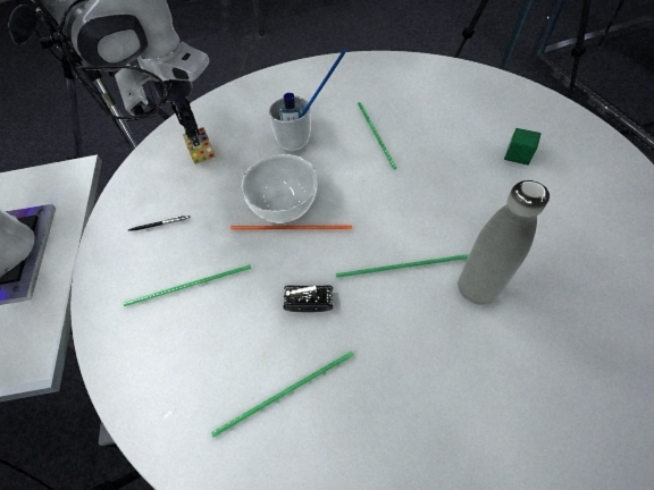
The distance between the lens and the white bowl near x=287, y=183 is 33.8 inches.
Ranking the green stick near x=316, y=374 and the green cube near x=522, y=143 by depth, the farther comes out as the green cube.
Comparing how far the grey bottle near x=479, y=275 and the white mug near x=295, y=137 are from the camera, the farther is the white mug.
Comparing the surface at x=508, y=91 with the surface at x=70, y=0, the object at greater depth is the surface at x=508, y=91.
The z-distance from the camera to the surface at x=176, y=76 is 28.6 inches.
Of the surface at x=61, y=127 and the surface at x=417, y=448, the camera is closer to the surface at x=417, y=448.
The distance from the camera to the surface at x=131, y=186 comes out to 35.6 inches.
